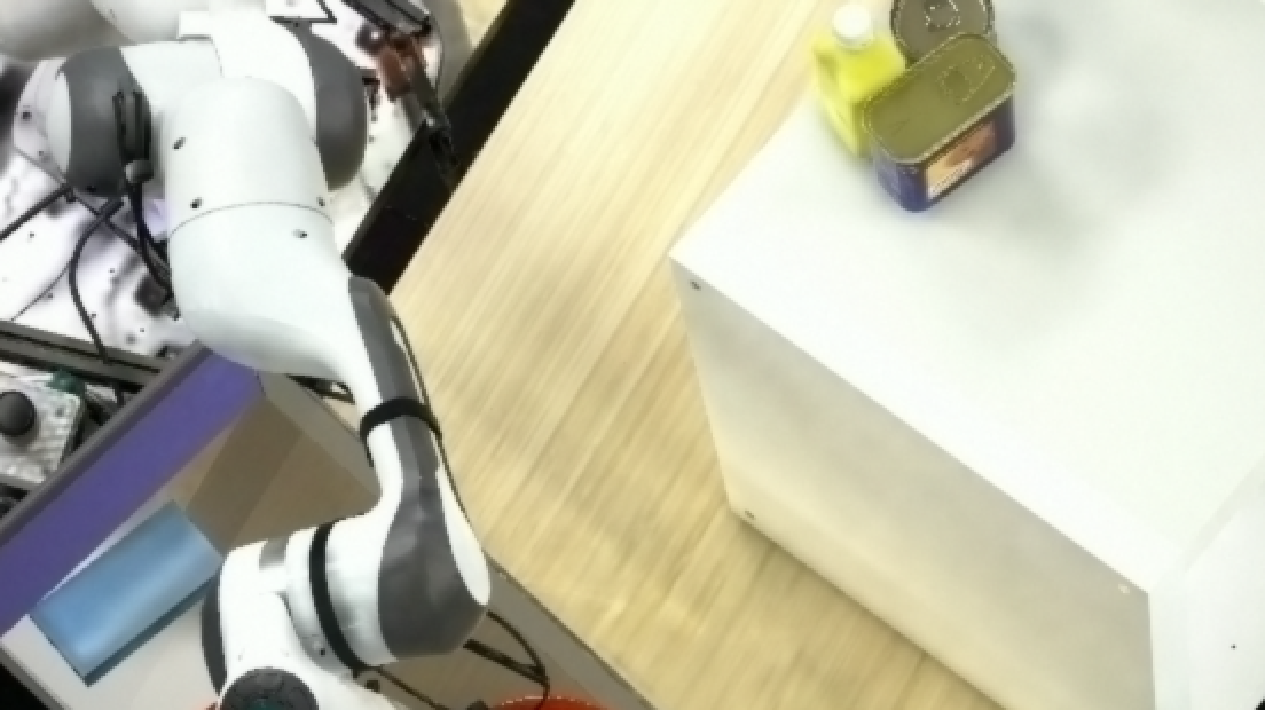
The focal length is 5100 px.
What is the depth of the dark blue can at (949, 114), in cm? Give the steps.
Actual size ≈ 11.3 cm
Edges: (875, 171), (1015, 66)
Size in the image = √((1015 - 875)² + (171 - 66)²) = 175 px
Depth = focal length × actual size / size in the image = 5100 × 11.3 / 175 = 329.3 cm
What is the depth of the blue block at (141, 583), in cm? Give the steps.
Actual size ≈ 13.3 cm
Edges: (57, 650), (203, 535)
Size in the image = √((203 - 57)² + (650 - 535)²) = 186 px
Depth = focal length × actual size / size in the image = 5100 × 13.3 / 186 = 364.7 cm
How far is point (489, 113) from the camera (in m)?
4.98
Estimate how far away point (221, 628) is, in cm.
324.1
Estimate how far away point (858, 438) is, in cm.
331.5
